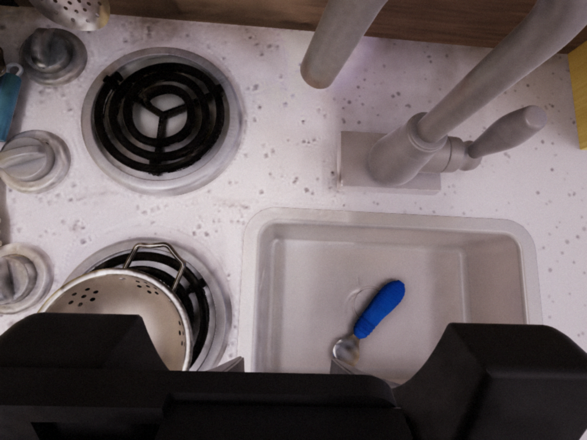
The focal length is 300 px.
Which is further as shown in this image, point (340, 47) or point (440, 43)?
point (440, 43)

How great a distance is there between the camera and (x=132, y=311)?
0.210 m

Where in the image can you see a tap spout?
(533, 34)

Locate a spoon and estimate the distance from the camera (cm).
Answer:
(348, 356), 30.1 cm

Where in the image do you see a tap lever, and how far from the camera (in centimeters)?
(496,138), 19.3 centimeters

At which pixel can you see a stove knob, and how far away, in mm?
(35,162), 235 mm

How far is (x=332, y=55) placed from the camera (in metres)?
0.124

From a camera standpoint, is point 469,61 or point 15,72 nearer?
point 15,72

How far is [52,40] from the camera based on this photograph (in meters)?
0.252

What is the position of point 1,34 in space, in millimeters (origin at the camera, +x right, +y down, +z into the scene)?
(-258, -164, 261)

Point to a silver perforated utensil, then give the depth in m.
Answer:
(97,23), 0.207 m

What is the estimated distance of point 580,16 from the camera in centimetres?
9.7

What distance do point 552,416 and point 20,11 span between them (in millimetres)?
422

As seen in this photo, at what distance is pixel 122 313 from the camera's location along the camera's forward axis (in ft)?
0.686

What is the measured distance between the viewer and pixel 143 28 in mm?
273

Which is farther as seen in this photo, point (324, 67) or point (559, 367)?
point (324, 67)

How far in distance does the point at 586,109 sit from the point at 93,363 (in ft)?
1.359

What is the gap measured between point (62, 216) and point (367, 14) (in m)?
0.265

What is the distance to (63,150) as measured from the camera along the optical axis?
0.806 feet

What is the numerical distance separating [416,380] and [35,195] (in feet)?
0.994

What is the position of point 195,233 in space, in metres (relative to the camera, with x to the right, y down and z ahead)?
(-0.082, 0.011, 0.248)

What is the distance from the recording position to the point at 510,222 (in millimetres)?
269
